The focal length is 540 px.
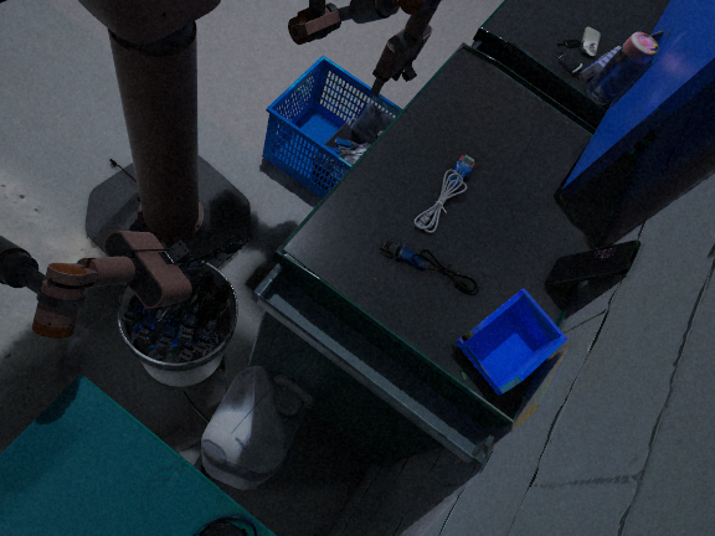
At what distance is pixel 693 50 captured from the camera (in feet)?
2.982

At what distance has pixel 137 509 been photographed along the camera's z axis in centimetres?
79.7

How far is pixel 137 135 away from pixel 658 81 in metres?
1.133

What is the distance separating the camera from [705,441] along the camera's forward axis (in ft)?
1.548

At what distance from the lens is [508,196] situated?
1.065 metres

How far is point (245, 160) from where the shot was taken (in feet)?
6.523

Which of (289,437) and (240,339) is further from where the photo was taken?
(240,339)

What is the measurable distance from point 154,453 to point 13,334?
0.984 metres

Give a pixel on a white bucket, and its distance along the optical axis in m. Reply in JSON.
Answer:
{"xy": [170, 372], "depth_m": 1.399}

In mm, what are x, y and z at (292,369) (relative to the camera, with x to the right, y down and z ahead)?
(-157, 243, 1293)

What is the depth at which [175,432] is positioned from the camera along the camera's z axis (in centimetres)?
154.4

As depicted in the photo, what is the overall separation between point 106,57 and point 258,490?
65.00 inches

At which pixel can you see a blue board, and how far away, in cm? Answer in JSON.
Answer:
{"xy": [698, 35], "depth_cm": 94.7}

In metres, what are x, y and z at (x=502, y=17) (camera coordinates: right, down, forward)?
(0.344, -0.597, 1.295)

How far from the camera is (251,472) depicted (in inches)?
46.72

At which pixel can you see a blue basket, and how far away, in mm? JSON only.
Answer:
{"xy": [302, 132], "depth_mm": 1769}

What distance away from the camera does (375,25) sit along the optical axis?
8.108 feet

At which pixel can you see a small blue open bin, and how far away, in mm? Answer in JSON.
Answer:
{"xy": [514, 350], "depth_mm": 920}

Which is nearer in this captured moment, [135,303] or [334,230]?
[334,230]

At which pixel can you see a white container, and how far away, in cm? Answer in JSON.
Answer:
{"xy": [265, 413], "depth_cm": 122.0}

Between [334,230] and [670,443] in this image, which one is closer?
[670,443]

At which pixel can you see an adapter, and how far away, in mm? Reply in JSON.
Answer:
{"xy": [189, 263], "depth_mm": 1015}

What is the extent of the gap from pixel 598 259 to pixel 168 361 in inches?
39.66
